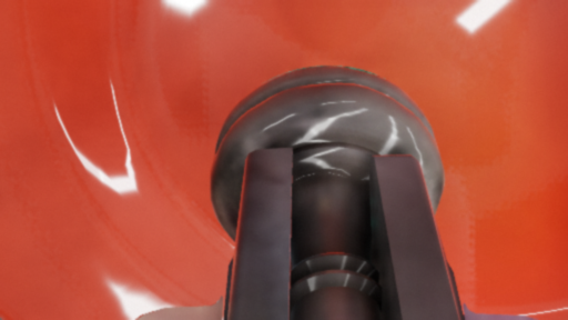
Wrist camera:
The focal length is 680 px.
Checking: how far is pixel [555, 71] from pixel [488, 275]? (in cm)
about 6.4 centimeters
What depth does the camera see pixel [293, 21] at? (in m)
about 0.133 meters
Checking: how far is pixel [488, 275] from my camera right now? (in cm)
about 18.0 centimeters
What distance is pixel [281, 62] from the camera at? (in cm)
about 13.9 centimeters
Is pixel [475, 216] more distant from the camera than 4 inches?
yes
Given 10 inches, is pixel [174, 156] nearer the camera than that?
yes
